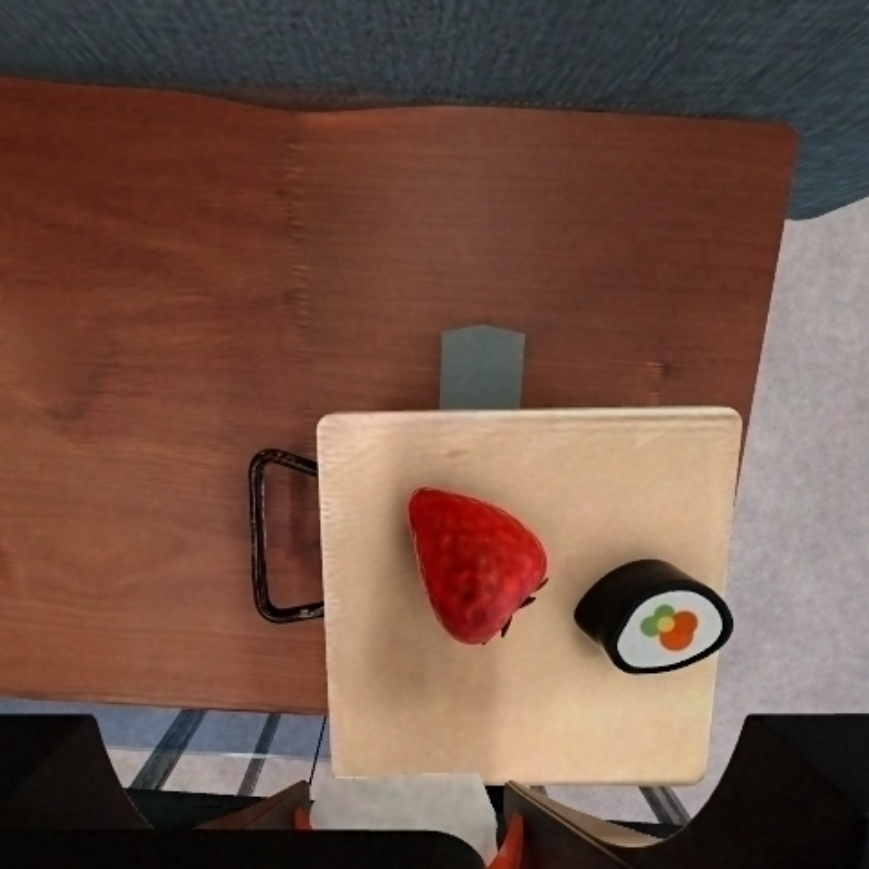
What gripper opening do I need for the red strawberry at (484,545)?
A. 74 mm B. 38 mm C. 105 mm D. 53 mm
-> B.
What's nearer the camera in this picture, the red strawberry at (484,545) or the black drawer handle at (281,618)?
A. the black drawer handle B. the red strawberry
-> B.
